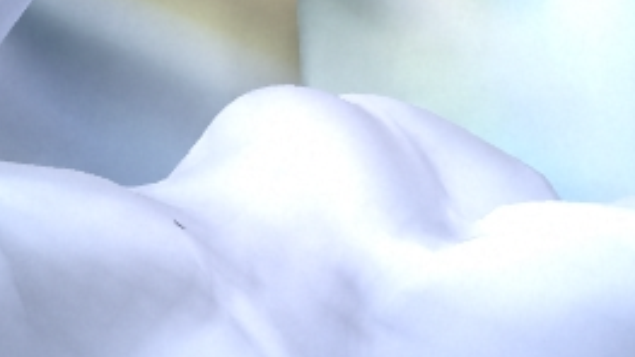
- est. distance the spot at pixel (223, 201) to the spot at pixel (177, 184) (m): 0.02
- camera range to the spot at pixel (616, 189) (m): 1.47
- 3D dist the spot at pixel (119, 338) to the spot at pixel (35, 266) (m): 0.03
